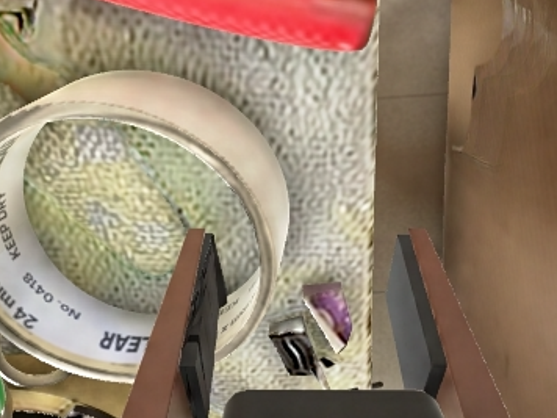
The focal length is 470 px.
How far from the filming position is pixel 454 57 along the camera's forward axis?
81.4 cm

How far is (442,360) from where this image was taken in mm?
94

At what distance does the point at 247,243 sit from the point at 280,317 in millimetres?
33

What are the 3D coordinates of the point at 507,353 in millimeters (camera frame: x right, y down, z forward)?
(360, 221, 761)

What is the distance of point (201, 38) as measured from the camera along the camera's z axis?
0.123 m

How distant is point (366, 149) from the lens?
140 mm

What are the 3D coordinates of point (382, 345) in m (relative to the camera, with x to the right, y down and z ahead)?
(0.276, 0.351, 1.287)

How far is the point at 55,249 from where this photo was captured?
0.158 m

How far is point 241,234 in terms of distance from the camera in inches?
6.08

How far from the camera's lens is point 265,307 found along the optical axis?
0.135 meters

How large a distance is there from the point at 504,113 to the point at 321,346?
1.922ft

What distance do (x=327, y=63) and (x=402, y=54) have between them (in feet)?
2.804

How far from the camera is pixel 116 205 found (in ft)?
0.492

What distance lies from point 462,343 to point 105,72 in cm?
11.0
